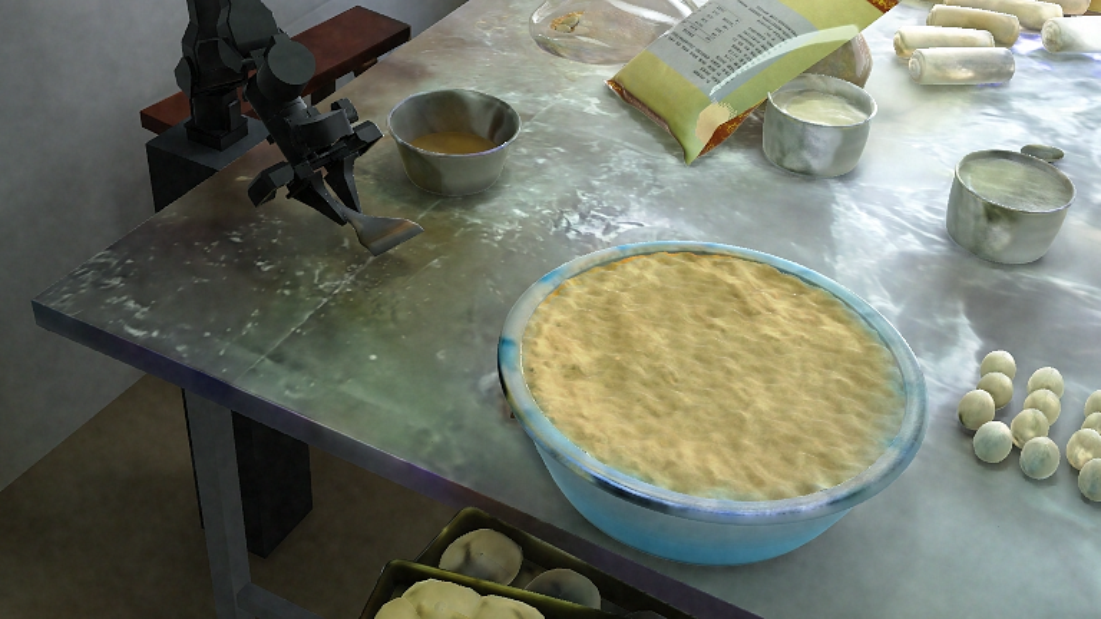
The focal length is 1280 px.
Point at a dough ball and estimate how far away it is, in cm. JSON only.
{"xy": [987, 440], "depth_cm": 137.9}
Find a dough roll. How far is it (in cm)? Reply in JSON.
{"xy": [997, 58], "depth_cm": 208.1}
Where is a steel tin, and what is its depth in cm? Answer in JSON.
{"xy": [988, 188], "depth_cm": 169.7}
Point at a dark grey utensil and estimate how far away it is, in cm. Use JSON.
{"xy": [367, 229], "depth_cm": 156.8}
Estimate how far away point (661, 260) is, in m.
1.437
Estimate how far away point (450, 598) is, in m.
1.173
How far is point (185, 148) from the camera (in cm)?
179.4
